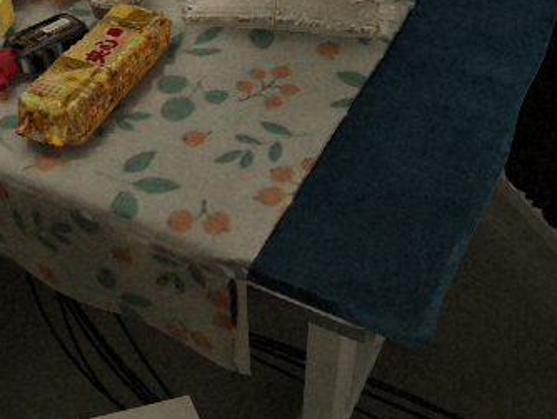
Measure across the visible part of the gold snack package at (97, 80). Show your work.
True span: about 6.3 cm
Edge pixels: (65, 52), (119, 99)
Span in the image = sqrt((119 - 65)^2 + (99 - 52)^2) = 72 px
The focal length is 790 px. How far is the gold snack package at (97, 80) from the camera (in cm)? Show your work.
Depth = focal length * true span / span in the image = 790 * 6.3 / 72 = 69.1 cm
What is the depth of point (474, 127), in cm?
71.1
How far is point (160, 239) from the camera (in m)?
0.60
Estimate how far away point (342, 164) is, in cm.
66.9
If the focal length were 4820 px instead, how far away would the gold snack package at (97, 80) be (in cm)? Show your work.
Depth = focal length * true span / span in the image = 4820 * 6.3 / 72 = 421.8 cm
